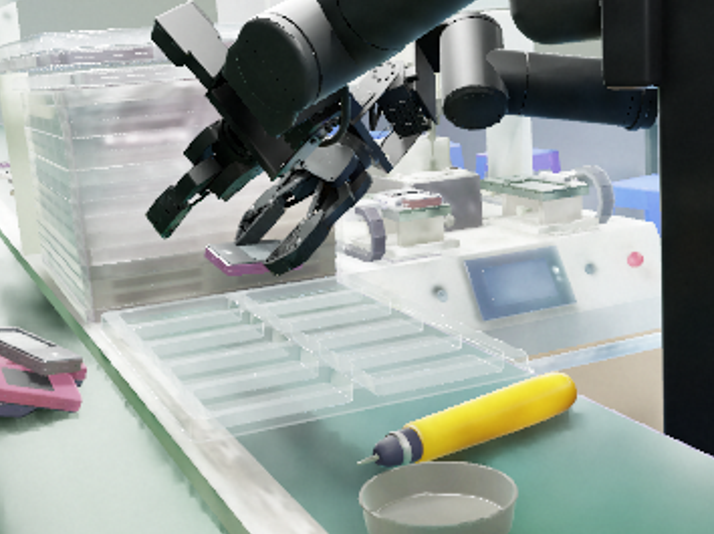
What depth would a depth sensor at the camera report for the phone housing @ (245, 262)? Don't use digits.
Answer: one hundred twenty-three centimetres
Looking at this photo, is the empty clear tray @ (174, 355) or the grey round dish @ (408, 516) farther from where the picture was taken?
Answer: the empty clear tray
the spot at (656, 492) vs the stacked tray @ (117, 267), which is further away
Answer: the stacked tray @ (117, 267)
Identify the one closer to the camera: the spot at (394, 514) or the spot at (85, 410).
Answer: the spot at (394, 514)
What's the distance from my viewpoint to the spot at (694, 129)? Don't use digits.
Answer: ninety-three centimetres
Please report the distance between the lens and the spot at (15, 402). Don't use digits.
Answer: one hundred six centimetres
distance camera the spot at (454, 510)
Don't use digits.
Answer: seventy-seven centimetres
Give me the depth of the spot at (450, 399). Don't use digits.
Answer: one hundred centimetres
